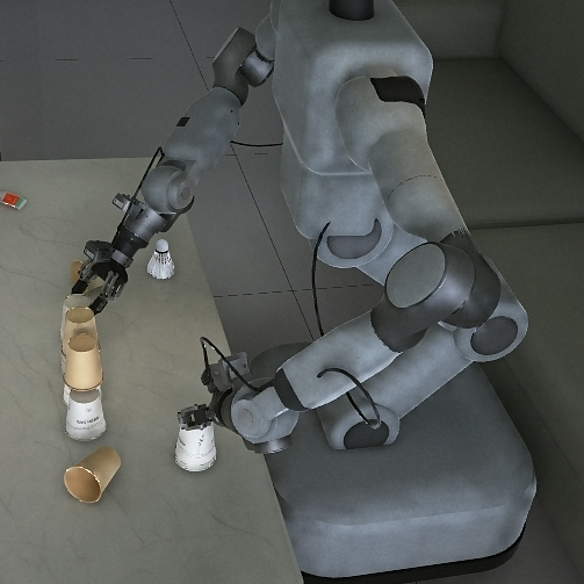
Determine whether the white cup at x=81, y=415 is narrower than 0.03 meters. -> no
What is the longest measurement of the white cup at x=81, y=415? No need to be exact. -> 0.1 meters
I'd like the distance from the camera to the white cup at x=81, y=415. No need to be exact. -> 1.8 meters
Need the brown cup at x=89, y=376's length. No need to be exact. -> 0.1 meters
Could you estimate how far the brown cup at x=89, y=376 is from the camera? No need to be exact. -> 1.8 meters
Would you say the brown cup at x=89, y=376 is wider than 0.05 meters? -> yes
